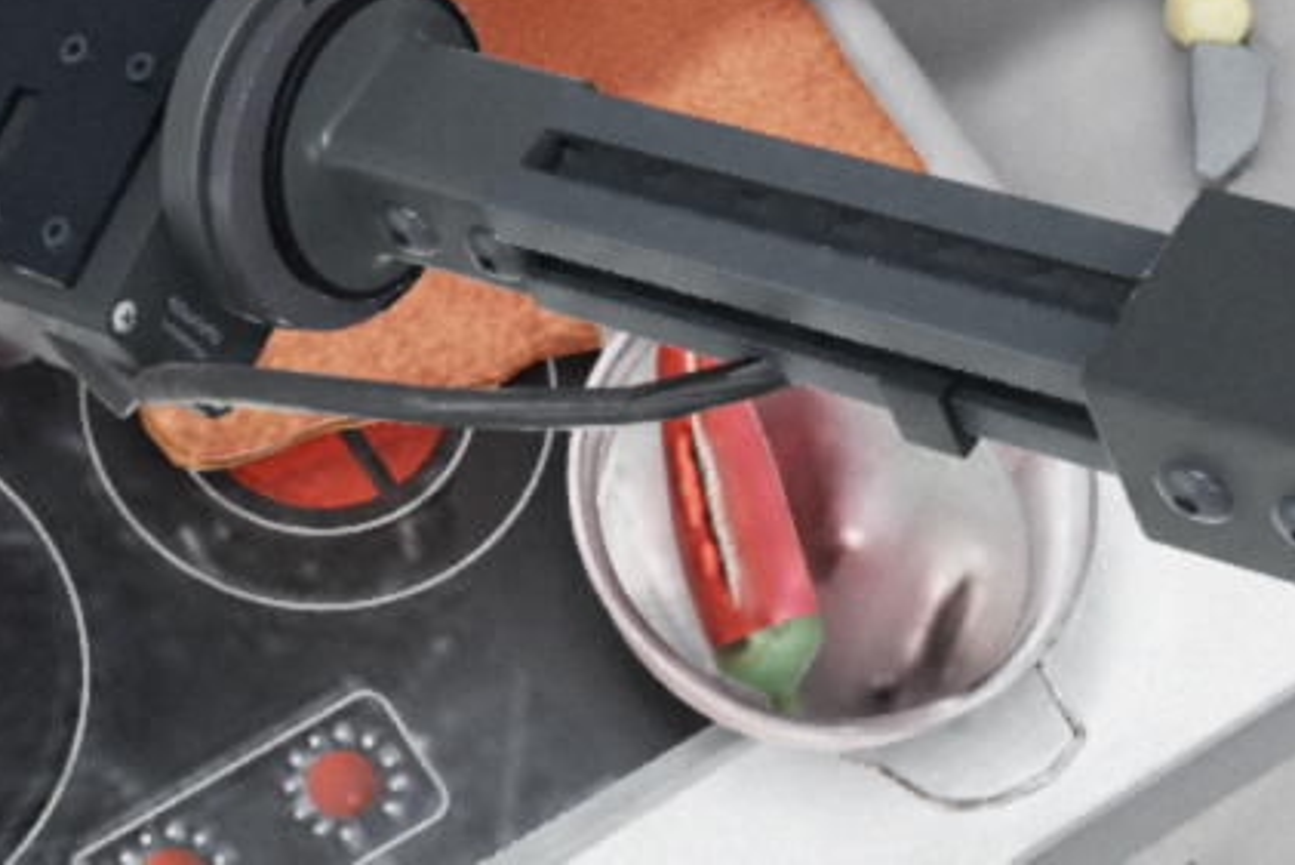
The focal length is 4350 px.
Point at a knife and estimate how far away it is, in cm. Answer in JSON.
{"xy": [1231, 78], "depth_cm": 91.4}
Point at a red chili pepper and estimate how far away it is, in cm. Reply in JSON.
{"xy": [749, 651], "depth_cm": 78.6}
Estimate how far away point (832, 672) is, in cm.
80.7
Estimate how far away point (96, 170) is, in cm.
53.4
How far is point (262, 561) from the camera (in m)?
0.812
